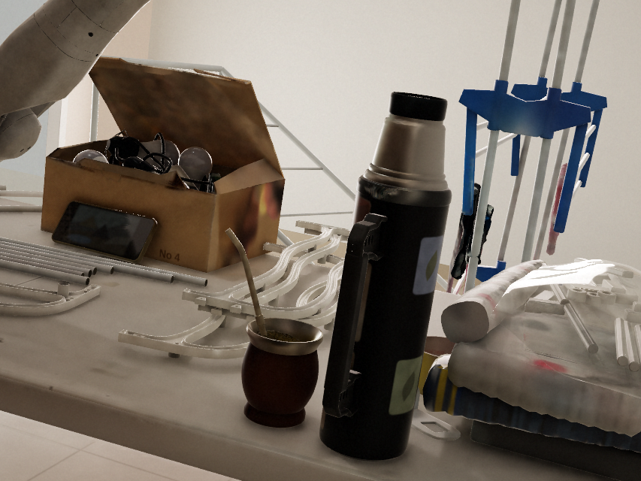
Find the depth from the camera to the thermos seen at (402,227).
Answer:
88.9 centimetres
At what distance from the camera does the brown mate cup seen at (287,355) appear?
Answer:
96.4 centimetres
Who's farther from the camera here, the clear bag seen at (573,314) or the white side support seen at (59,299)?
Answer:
the white side support
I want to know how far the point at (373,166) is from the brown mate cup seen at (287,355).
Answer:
20.9 centimetres
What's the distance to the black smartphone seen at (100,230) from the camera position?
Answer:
156.0 centimetres
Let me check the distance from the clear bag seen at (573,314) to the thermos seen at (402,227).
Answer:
21.8 centimetres
